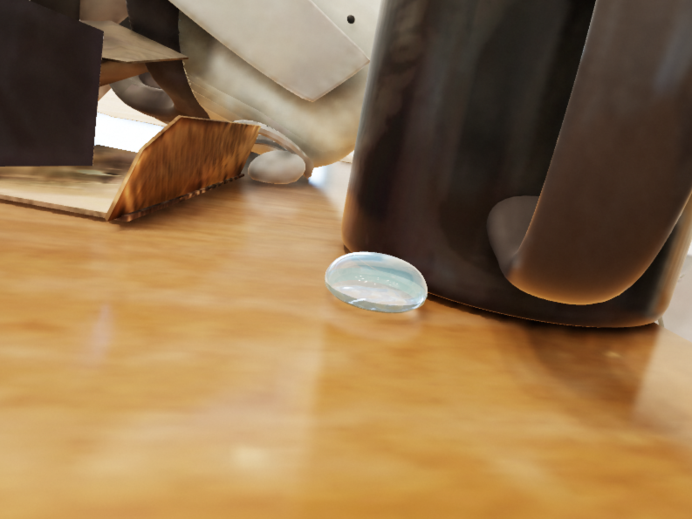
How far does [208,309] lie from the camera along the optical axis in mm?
88

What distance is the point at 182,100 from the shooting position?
0.23 meters

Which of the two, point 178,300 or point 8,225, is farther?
point 8,225

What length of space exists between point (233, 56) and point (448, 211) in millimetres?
128

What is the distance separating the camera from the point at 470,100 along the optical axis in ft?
0.32

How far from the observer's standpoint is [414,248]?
0.11 meters

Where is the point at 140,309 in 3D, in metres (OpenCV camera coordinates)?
(-0.032, 0.008, 0.083)

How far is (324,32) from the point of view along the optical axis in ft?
0.63

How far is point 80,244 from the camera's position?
107mm

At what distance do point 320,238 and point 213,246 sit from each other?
0.108 ft

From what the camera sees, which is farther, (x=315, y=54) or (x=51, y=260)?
(x=315, y=54)

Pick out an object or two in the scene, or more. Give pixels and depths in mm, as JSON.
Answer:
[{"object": "glass pebble", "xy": [379, 281], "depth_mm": 94}]

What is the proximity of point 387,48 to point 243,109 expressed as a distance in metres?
0.11

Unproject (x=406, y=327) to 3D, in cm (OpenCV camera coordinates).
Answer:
(1.1, 1.2, 9.4)

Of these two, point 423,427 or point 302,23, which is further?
point 302,23

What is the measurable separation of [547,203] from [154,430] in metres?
0.05

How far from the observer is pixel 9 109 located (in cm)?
13.3

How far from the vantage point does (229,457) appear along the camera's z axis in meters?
0.05
